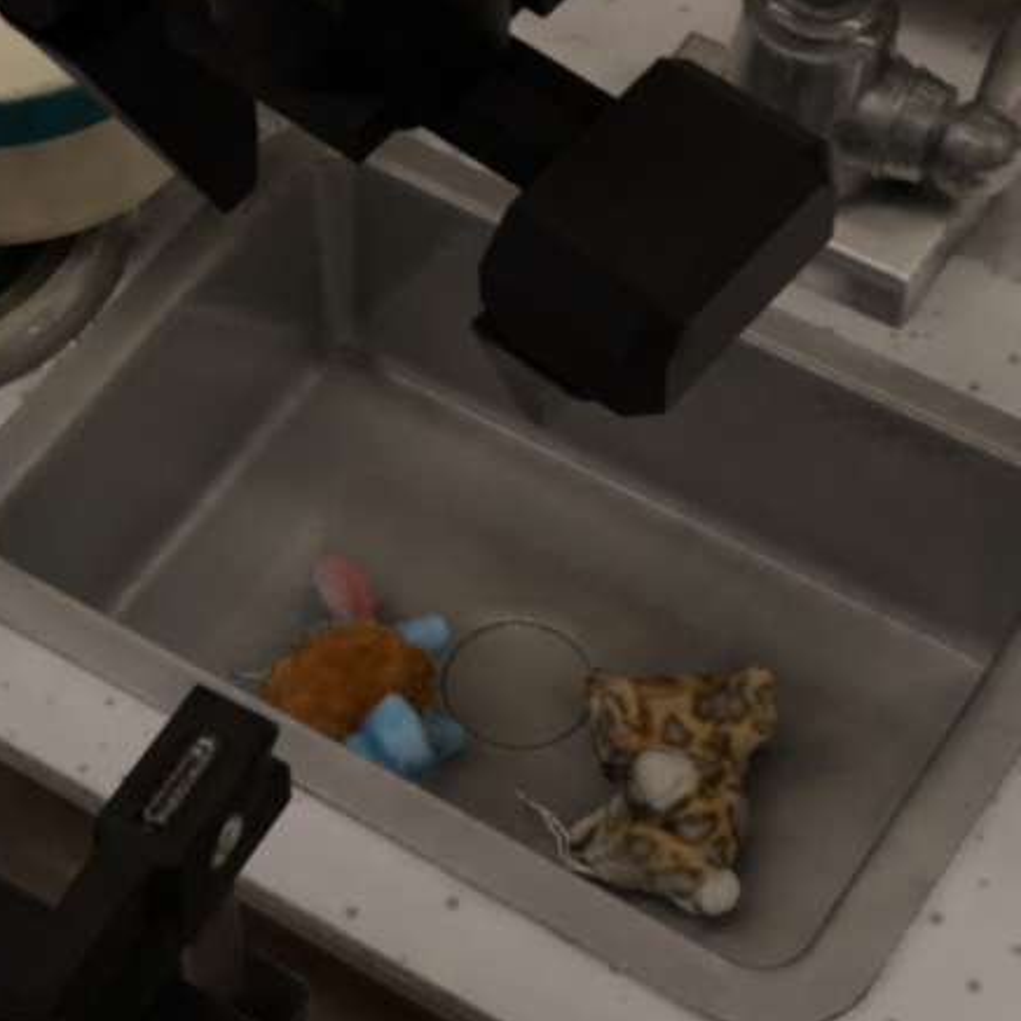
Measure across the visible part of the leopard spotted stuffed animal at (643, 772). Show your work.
True size ≈ 5.6 cm
Opposite edges: (619, 887), (664, 674)
Size in the image = √((664 − 619)² + (887 − 674)²) = 218 px
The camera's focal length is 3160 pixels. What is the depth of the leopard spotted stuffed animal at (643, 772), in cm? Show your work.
Distance from the camera = focal length × true size ÷ size in the image = 3160 × 5.6 ÷ 218 = 81.2 cm
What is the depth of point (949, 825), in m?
0.715
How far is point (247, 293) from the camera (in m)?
0.841
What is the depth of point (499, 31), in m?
0.591
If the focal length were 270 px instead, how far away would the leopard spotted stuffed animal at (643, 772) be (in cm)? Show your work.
Distance from the camera = focal length × true size ÷ size in the image = 270 × 5.6 ÷ 218 = 6.9 cm
